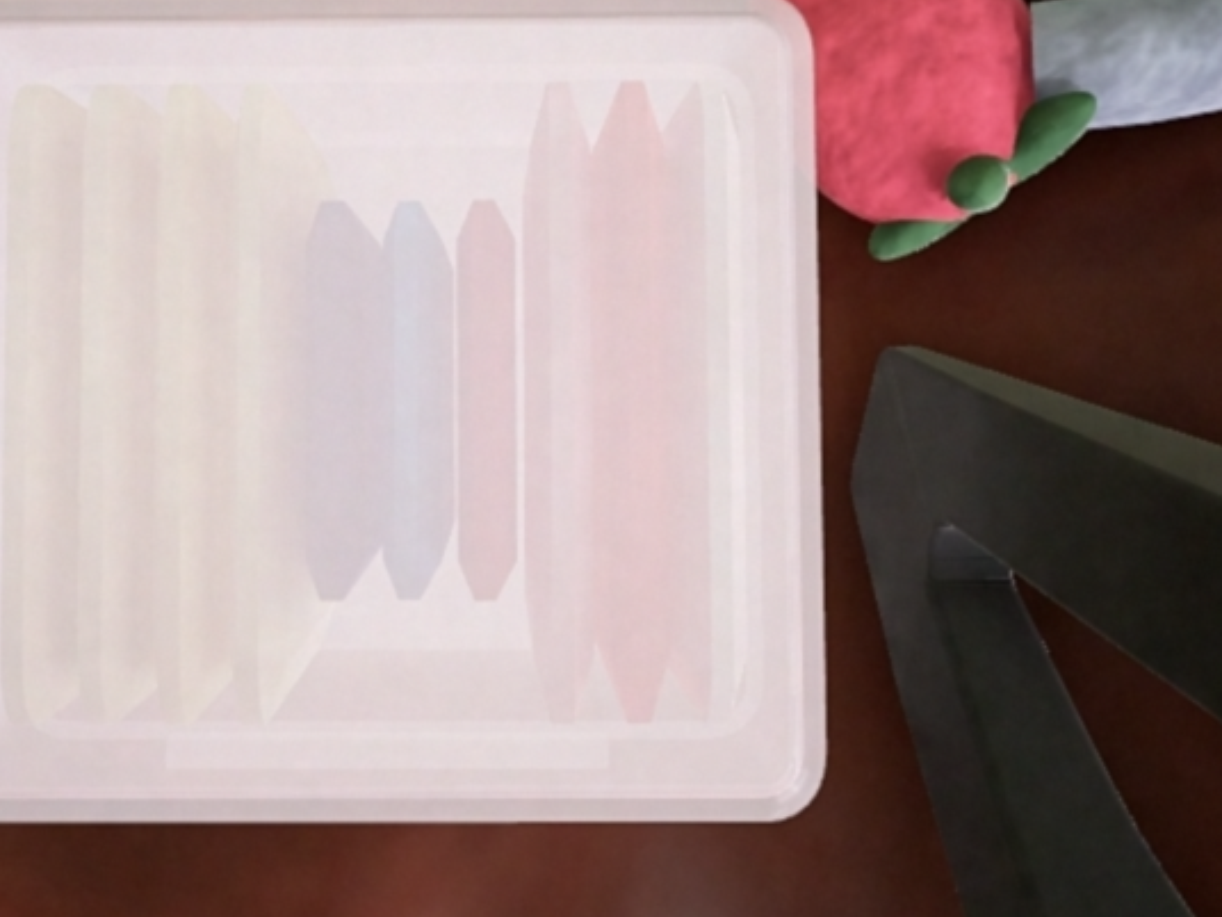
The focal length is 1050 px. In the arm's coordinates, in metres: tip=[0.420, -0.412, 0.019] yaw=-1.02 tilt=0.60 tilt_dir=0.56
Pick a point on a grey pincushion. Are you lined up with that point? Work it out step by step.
Grey pincushion: at (892, 147)
Where the gripper would land if lowered vertically: (426, 426)
Gap right in the picture ≈ 0.037 m
Gap up in the picture ≈ 0.023 m
Picture right, in the arm's axes = (cos(yaw), sin(yaw)) = (cos(-1.02), sin(-1.02)) = (0.523, -0.852)
Picture up, in the arm's axes = (-sin(yaw), cos(yaw)) = (0.852, 0.523)
Move = gap right × picture right + gap up × picture up = 0.037 × (0.523, -0.852) + 0.023 × (0.852, 0.523) = (0.039, -0.019) m
New position = tip + move = (0.420, -0.412) + (0.039, -0.019) = (0.459, -0.431) m
Distance to move = √(0.039² + (-0.019)²) = 0.043 m
Lined up (within 0.02 m)? 0.043 ≥ 0.02, so no
